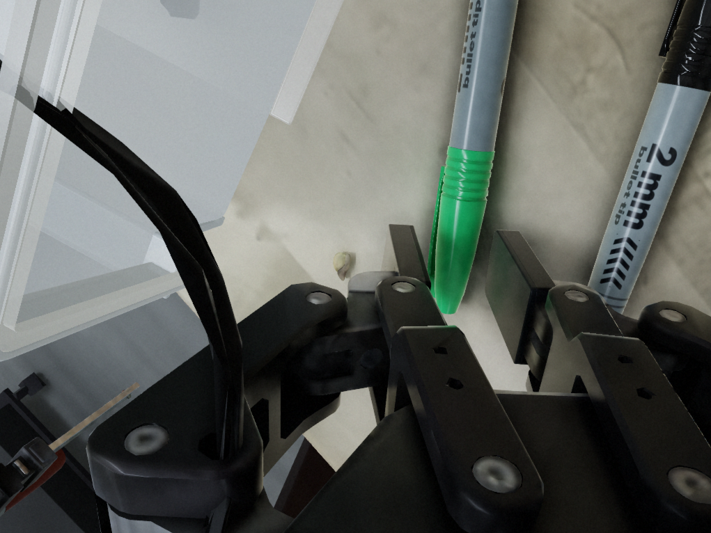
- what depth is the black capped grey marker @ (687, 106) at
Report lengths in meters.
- About 0.144 m from the camera.
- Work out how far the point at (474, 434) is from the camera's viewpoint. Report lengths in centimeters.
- Roughly 7.8 cm from the viewpoint.
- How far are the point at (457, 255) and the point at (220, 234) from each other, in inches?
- About 3.2 in, straight-line.
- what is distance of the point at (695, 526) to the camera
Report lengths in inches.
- I'd say 2.7 in.
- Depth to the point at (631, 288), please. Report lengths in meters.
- Roughly 0.163 m.
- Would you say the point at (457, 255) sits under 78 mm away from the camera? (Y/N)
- N
